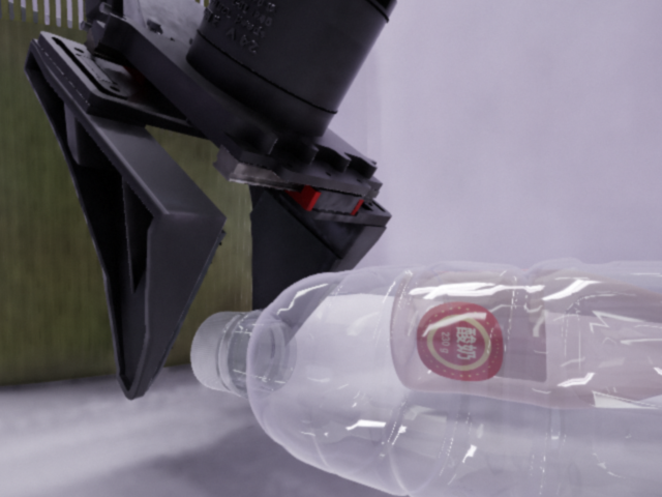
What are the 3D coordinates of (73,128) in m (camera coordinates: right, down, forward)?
(-0.081, -0.038, 0.145)

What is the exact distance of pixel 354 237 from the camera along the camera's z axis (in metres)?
0.191

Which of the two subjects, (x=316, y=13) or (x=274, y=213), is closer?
(x=316, y=13)

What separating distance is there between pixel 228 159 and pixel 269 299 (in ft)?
0.315

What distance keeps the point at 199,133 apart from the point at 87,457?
0.122 m

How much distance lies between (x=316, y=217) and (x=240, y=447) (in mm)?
88

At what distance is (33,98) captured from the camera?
0.250 metres

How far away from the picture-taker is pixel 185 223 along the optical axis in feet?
0.393

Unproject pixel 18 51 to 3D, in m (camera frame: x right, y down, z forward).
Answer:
(-0.168, -0.106, 0.246)

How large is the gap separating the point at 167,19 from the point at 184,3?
27mm

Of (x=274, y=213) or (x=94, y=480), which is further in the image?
(x=274, y=213)

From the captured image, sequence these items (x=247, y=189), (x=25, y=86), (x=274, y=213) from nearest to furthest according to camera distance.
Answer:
(x=274, y=213) < (x=25, y=86) < (x=247, y=189)

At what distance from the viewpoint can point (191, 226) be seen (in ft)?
0.400

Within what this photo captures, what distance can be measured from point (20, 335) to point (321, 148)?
8.21 inches

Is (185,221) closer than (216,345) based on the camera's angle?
Yes

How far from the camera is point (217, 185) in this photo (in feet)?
0.977

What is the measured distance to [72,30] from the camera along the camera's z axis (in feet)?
0.835

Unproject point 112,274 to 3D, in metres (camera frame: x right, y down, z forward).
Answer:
(-0.076, 0.009, 0.161)

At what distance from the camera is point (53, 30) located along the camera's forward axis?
0.251 m

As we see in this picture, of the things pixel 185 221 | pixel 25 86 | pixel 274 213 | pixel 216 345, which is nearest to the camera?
pixel 185 221

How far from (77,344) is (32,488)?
0.134 meters

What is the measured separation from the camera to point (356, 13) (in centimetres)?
14.2

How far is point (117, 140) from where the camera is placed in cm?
13.3
